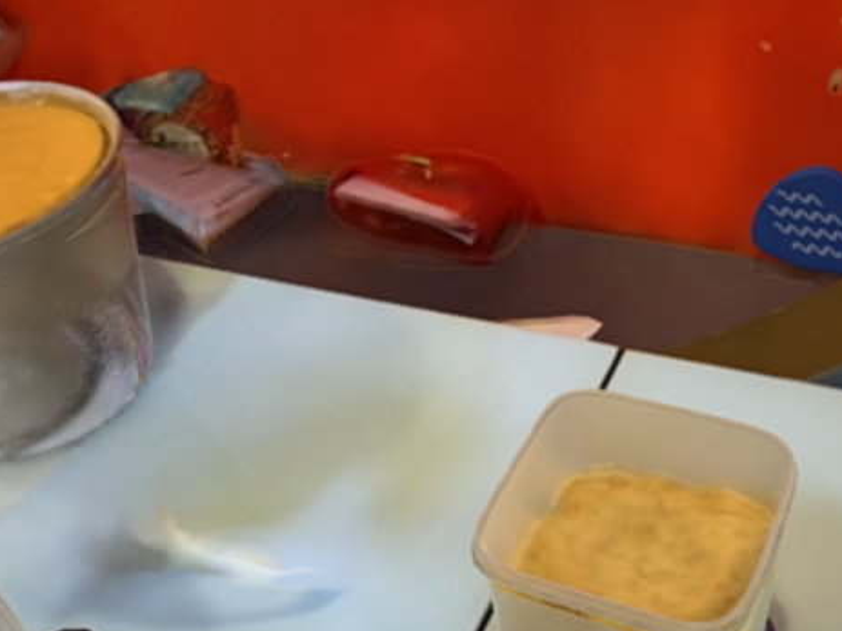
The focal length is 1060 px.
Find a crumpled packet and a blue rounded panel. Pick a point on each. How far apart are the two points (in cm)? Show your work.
Crumpled packet: pixel (144, 120), depth ≈ 180.7 cm
Blue rounded panel: pixel (837, 235), depth ≈ 148.2 cm
Gap in the image plane ≈ 112.2 cm
Depth gap = 180.7 - 148.2 = 32.5 cm
Straight-line distance = sqrt(gap in the image plane^2 + depth gap^2) = sqrt(112.2^2 + 32.5^2) = 116.8 cm
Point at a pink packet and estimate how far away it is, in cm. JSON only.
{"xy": [217, 179], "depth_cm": 173.5}
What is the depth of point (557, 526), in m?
0.444
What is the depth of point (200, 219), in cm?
165.0
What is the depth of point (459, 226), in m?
1.593
